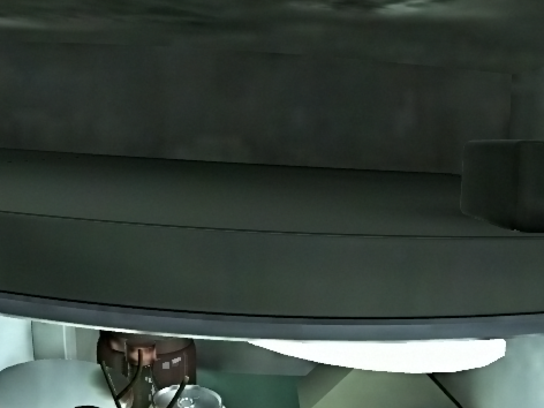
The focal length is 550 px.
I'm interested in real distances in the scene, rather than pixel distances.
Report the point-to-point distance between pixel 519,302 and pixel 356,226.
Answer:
63mm.
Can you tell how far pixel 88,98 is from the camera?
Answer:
750mm.
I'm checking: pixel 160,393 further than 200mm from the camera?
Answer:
Yes.
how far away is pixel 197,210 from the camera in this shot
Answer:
215mm.
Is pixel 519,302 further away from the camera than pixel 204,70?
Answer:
No.
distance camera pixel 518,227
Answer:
180mm.
